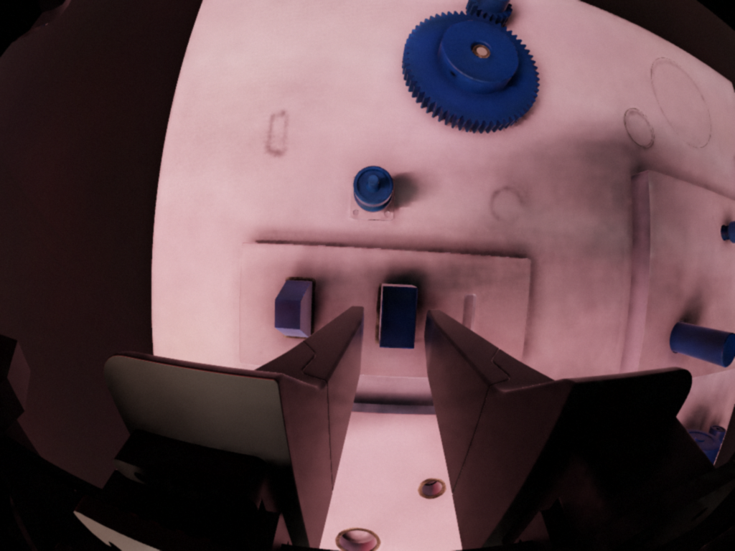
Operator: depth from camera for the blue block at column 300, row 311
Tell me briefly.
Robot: I'd estimate 11.1 cm.
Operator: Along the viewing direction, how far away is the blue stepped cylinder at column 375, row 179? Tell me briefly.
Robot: That's 10.2 cm.
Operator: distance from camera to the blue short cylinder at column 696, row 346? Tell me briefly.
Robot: Maybe 10.3 cm.
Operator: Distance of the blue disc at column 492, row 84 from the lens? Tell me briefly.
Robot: The blue disc at column 492, row 84 sits about 11.4 cm away.
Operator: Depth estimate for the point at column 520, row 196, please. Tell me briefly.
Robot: It's about 13.5 cm away.
